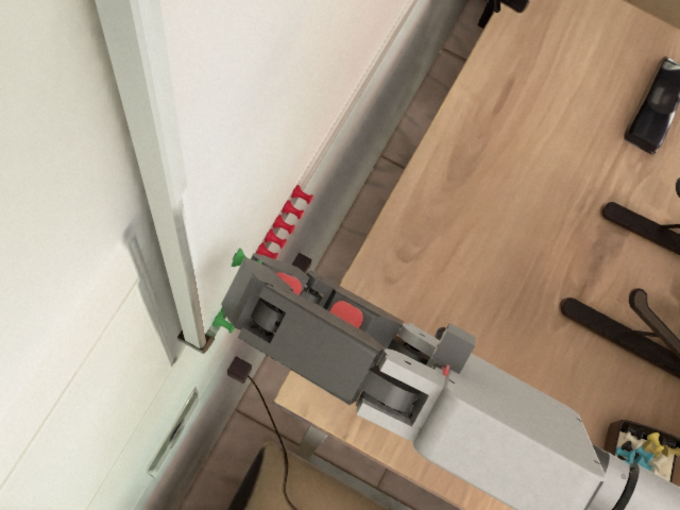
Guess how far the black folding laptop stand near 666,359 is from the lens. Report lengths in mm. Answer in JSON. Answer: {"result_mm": 1110}
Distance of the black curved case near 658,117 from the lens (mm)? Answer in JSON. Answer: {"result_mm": 1207}
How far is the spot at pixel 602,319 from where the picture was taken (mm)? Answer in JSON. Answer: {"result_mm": 1118}
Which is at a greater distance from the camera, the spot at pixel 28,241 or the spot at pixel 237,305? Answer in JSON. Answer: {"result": "spot at pixel 237,305"}
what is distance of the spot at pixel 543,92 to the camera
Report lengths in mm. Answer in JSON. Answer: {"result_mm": 1236}
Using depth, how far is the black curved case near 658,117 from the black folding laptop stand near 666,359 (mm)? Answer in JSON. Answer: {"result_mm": 349}
